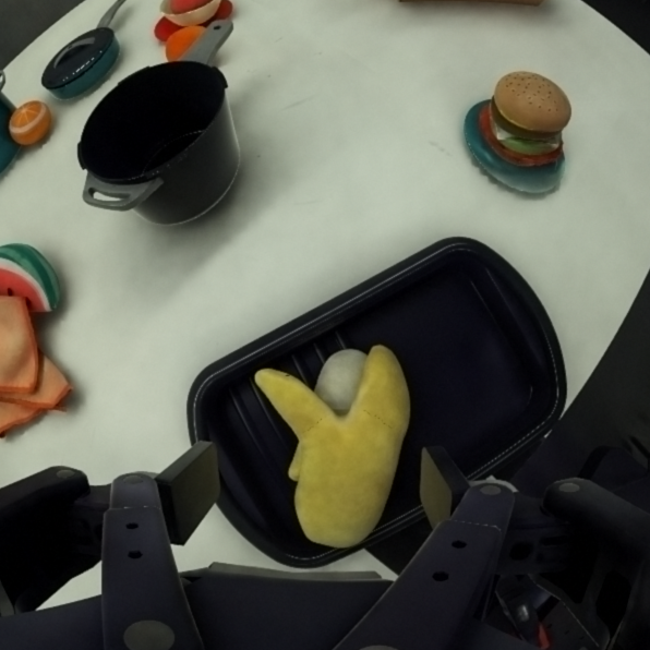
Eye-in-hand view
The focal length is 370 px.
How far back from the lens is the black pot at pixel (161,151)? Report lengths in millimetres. approximately 288 millimetres
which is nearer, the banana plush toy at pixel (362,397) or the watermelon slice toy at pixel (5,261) the banana plush toy
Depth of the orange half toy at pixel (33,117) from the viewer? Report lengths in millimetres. approximately 275 millimetres
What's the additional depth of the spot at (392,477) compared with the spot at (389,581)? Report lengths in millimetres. approximately 145 millimetres
